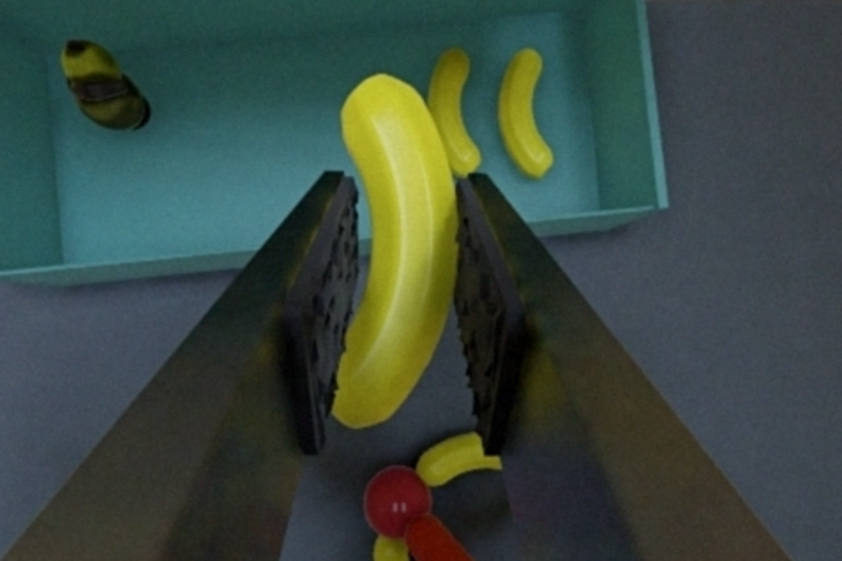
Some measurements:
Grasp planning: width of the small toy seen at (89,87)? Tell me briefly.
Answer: 27 mm wide.
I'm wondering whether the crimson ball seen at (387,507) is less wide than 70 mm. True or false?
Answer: true
